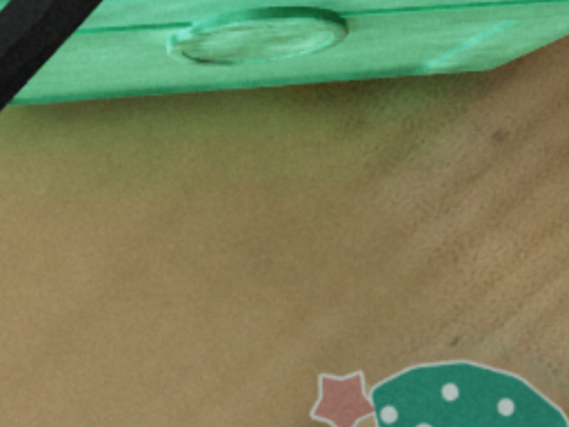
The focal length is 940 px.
From the lens, pixel [323, 388] is about 20.6 centimetres away.
The camera is separated from pixel [61, 219] by 19.9 centimetres.
From the viewpoint of this photo, pixel [383, 47] is 18.9 centimetres away.
The depth of pixel [125, 161] is 20.3 centimetres.
The distance between the lens and pixel [441, 163] is 21.7 centimetres.
The real-world distance between pixel [441, 163] and pixel [61, 219] is approximately 8.5 centimetres.
